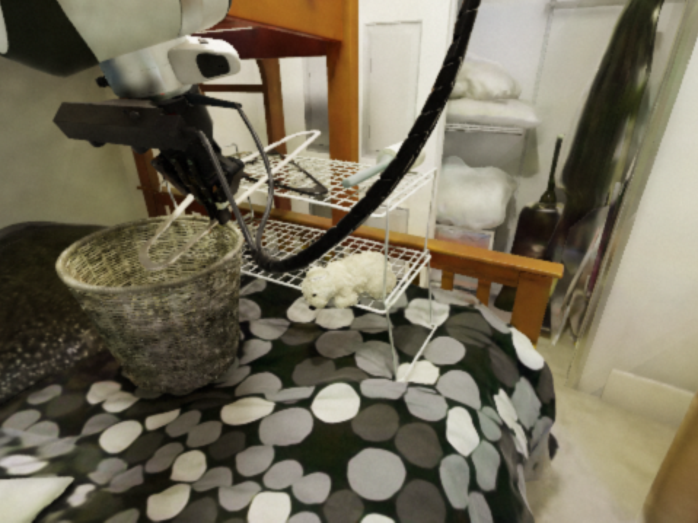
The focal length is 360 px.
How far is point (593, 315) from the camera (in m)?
1.607
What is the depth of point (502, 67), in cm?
173.3
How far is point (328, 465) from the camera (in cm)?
54.7
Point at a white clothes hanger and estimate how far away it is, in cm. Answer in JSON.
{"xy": [187, 245], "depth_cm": 46.4}
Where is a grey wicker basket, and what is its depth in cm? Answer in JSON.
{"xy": [166, 364], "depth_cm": 63.4}
